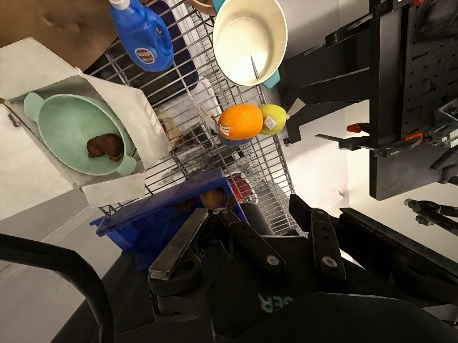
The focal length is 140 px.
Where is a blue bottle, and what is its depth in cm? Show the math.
Position in the image: (143, 43)
Endpoints: (121, 42), (164, 24)
Span in the image = sqrt((164 - 121)**2 + (42 - 24)**2) = 47 px
Physical span ~ 7.4 cm
Distance = focal length * physical span / span in the image = 140 * 7.4 / 47 = 22.0 cm
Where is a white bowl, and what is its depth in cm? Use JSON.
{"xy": [237, 19], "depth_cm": 26.4}
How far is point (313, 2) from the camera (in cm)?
80.8
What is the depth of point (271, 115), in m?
0.265
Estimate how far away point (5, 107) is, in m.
0.194
